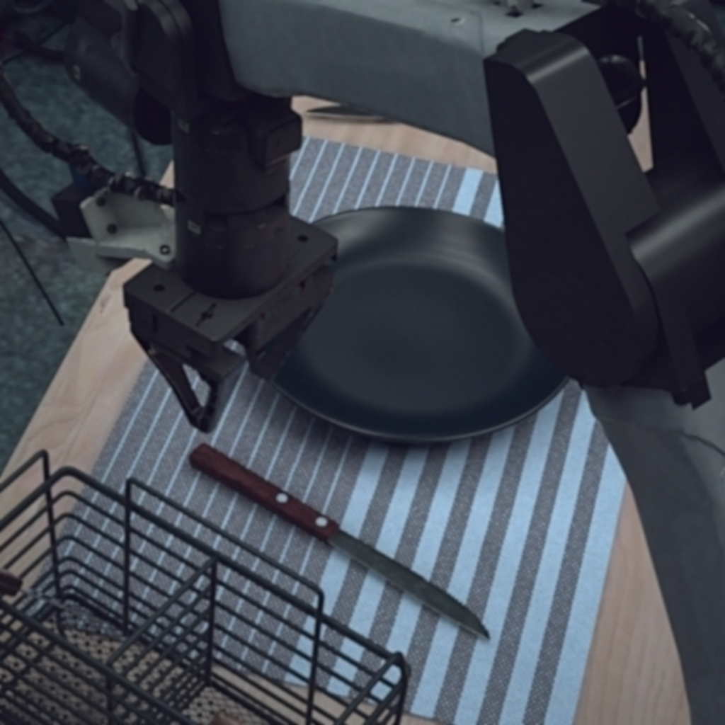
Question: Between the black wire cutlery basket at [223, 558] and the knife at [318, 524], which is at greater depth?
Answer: knife

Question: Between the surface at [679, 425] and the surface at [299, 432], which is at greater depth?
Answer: surface at [299, 432]

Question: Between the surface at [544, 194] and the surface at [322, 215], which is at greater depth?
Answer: surface at [322, 215]

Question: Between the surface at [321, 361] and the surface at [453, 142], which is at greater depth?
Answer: surface at [453, 142]

